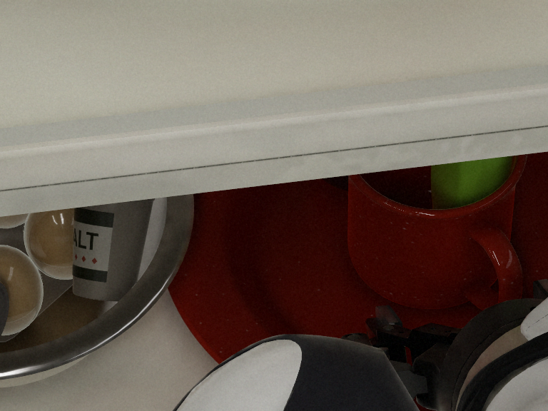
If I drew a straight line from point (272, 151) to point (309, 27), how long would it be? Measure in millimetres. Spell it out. fifty-five millimetres
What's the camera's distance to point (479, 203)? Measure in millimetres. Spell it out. one thousand one hundred fifty-one millimetres
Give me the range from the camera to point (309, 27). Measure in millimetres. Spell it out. nine hundred sixty-three millimetres
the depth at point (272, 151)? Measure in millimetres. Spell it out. nine hundred forty-two millimetres
